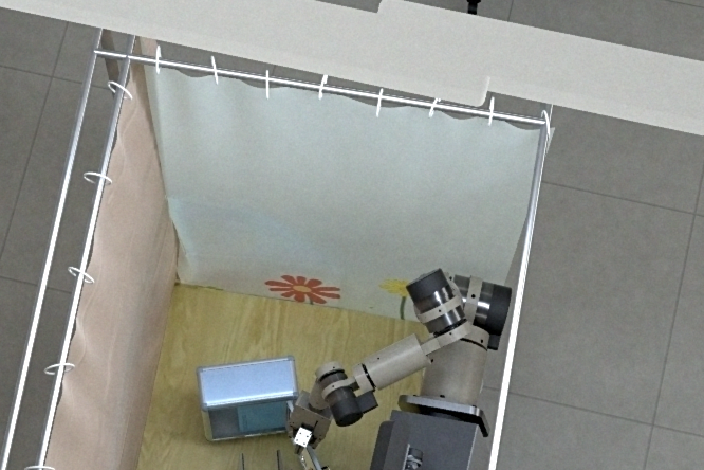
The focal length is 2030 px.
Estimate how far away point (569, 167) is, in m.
5.52
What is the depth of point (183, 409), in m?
4.63
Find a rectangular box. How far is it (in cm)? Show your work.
Pixel: (251, 382)
Endpoints: (199, 405), (299, 392)
Apparent size = √((299 - 199)² + (405 - 392)²) = 101 px
Actual size ≈ 21.3 cm
Depth = focal length × actual size / apparent size = 2030 × 21.3 / 101 = 428.1 cm
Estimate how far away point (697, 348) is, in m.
5.36
